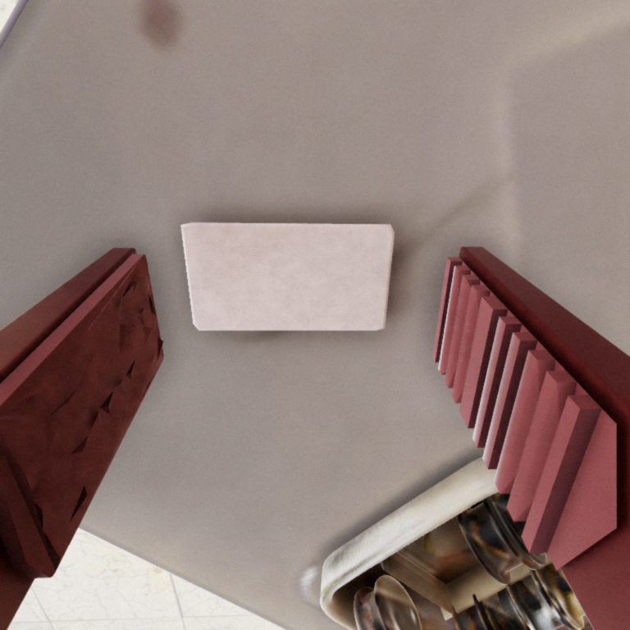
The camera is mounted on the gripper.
Which has the larger distance to the camera, the small white label at x=262, y=258 or point x=75, y=370? Use a full sentence. Between the small white label at x=262, y=258 and point x=75, y=370, the more distant from the lens is the small white label at x=262, y=258.
farther from camera: point x=616, y=363 or point x=279, y=323? Use a full sentence. In terms of distance to the camera, between point x=616, y=363 and point x=279, y=323 the larger belongs to point x=279, y=323.
Please report the distance between the lens and point x=449, y=317. Use a full sentence. The camera sees point x=449, y=317 at a depth of 74 millimeters.
distance from camera to point x=61, y=454? Use a full sentence. Measured from the camera, point x=61, y=454 is 48 millimeters away.
Work out how far point x=275, y=294 is from the camera's viewpoint. Use a full sentence. The camera sees point x=275, y=294 at a depth of 93 millimeters.
What depth does the camera see point x=344, y=593 at? Use a full sentence. Point x=344, y=593 sits 139 millimeters from the camera.
